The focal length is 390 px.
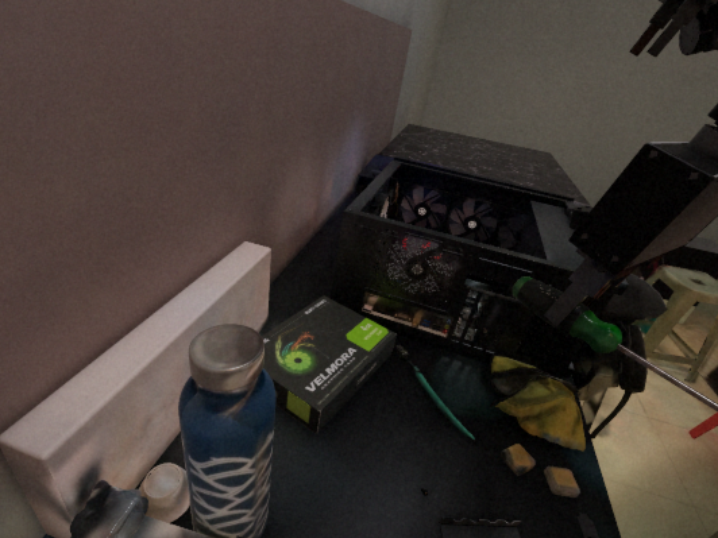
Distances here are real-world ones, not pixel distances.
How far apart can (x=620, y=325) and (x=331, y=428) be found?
1.043 m

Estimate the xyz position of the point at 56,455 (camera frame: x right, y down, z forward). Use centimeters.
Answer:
(-23.4, 14.4, 28.8)

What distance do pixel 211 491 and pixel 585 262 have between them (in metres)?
0.372

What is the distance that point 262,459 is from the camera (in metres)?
0.314

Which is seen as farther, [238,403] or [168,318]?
[168,318]

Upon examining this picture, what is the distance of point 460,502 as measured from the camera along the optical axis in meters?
0.460

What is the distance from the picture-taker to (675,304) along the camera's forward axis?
1825 millimetres

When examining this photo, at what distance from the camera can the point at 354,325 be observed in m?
0.643

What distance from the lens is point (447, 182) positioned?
944 millimetres

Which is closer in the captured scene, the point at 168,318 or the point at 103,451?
the point at 103,451

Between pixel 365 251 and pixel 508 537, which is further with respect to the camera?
pixel 365 251

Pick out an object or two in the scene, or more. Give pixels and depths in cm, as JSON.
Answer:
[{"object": "crumpled yellow fabric", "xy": [522, 382], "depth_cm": 62.5}, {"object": "yellowish rounded block", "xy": [513, 456], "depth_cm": 51.3}, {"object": "black printed carton", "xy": [311, 372], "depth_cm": 53.6}]

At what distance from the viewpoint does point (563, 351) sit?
0.634 metres

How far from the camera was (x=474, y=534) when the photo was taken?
16.86 inches

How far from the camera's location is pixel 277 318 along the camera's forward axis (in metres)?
0.696

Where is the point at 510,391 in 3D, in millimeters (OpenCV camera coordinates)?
(237, 194, 616)

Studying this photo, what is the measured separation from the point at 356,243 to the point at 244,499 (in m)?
0.415

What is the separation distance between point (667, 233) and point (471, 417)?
38.3 centimetres
